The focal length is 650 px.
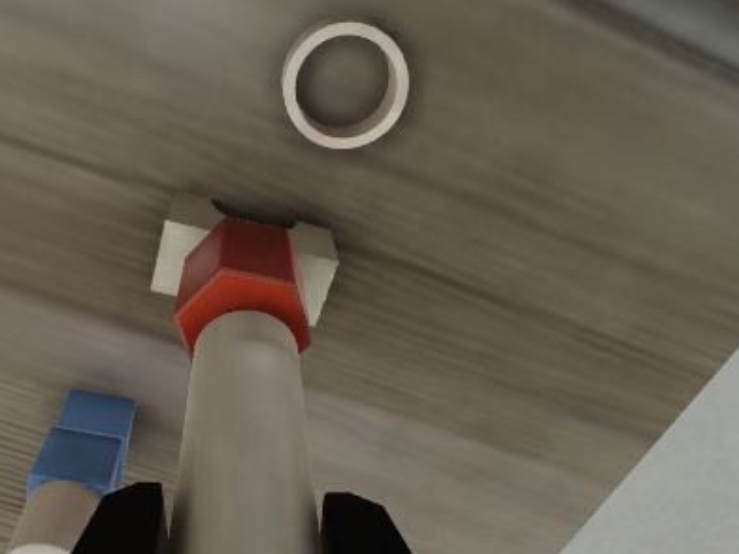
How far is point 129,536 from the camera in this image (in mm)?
105

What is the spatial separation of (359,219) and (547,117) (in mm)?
74

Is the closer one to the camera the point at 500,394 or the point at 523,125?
the point at 523,125

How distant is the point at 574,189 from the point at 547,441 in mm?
123

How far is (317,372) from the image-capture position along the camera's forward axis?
0.280 meters

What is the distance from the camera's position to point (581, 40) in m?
0.233

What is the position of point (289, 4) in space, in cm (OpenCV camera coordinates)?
(-2.7, -8.9, 21.1)

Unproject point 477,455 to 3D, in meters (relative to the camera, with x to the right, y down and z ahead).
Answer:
(0.048, 0.083, 0.315)

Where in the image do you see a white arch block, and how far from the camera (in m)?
[174, 247], 0.213 m

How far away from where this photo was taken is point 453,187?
250mm

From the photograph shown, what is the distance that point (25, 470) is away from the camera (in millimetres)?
281

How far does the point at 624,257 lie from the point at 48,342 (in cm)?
23.5

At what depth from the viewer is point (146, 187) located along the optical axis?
23.0 centimetres

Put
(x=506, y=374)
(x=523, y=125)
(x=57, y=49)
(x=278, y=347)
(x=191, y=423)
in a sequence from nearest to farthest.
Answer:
1. (x=191, y=423)
2. (x=278, y=347)
3. (x=57, y=49)
4. (x=523, y=125)
5. (x=506, y=374)

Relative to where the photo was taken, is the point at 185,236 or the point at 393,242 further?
the point at 393,242

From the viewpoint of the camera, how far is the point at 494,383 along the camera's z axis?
29.7 centimetres

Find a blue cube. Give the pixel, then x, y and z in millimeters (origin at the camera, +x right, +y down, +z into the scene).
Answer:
(93, 419), at (-114, 59, 253)

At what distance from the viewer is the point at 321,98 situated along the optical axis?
0.227 metres

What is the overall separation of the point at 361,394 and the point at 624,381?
11.4 centimetres
